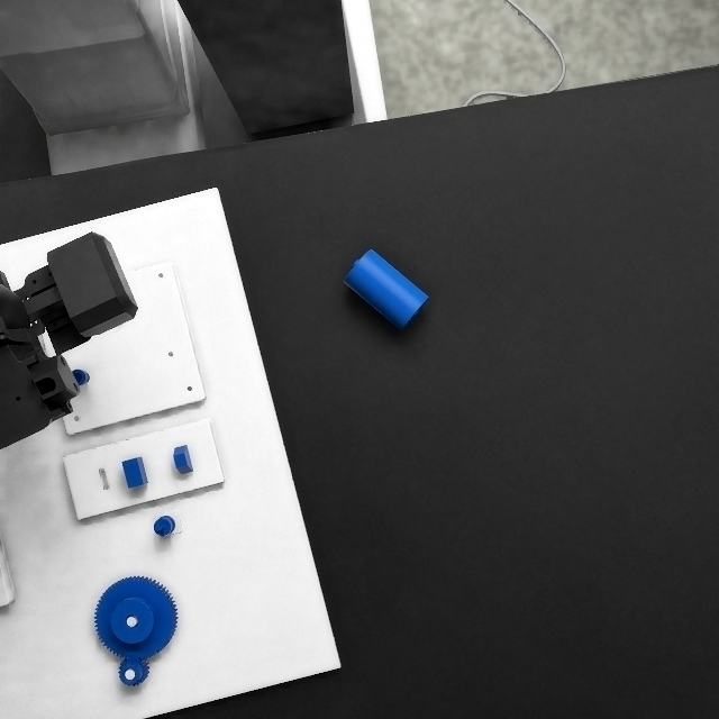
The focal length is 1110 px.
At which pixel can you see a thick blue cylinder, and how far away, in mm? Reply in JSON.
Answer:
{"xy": [385, 278], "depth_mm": 836}

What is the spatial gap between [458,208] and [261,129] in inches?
24.20

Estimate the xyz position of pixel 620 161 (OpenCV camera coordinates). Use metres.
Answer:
(0.204, -0.155, 0.867)

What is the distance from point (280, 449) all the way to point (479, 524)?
164mm

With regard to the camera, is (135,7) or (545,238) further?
(135,7)

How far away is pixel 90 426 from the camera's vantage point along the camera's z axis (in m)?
0.856

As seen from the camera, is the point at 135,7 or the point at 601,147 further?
the point at 135,7

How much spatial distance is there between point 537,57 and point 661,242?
944 mm

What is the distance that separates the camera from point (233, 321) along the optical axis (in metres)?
0.864

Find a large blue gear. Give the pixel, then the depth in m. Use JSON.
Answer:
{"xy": [125, 594], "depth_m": 0.848}

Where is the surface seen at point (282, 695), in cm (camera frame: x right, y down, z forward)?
(-5.9, 26.0, 85.9)

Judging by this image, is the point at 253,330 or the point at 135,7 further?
the point at 135,7

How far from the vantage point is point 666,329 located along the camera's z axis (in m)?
0.861

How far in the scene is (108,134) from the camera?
1.340 m

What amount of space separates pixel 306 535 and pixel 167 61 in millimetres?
639

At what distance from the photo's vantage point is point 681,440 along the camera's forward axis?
858mm

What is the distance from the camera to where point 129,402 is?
85.6cm

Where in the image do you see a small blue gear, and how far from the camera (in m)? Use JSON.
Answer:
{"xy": [140, 676], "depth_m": 0.842}

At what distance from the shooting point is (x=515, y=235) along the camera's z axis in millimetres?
867

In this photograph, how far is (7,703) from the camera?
857 mm
